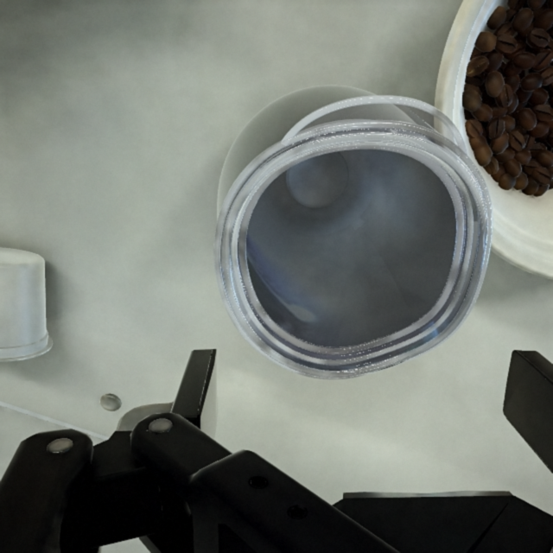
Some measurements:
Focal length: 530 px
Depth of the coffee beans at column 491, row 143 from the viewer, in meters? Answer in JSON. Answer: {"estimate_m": 0.242}
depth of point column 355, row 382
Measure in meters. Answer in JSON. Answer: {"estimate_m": 0.309}
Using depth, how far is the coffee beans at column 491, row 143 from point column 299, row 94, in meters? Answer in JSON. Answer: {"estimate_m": 0.104}
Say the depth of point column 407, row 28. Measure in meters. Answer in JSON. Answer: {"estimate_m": 0.235}
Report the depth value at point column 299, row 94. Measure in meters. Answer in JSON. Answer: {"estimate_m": 0.190}
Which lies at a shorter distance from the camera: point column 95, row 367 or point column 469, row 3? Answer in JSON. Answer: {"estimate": "point column 469, row 3"}
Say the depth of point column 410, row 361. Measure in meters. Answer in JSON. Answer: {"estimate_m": 0.305}
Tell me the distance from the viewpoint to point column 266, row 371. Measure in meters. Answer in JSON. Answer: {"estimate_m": 0.304}
